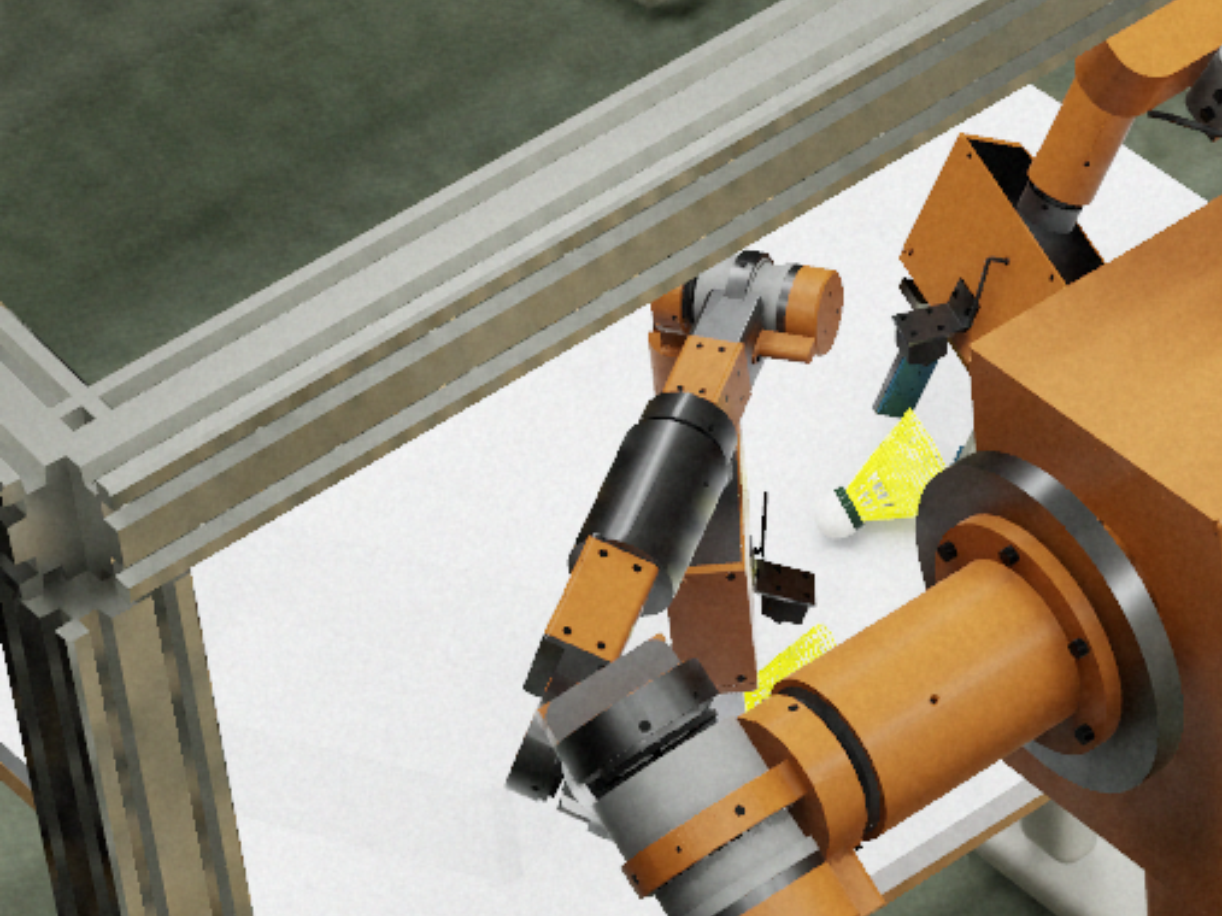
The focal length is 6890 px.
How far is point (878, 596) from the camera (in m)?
3.875
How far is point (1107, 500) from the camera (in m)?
3.066
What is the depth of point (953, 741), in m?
3.026
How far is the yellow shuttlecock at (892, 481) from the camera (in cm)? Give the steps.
Physical size: about 7.9 cm
Endpoints: (835, 537), (932, 443)
Size in pixels = sqrt((932 - 835)^2 + (537 - 443)^2) = 135 px
Distance = focal length * physical size / size in pixels = 6890 * 7.9 / 135 = 403.2 cm
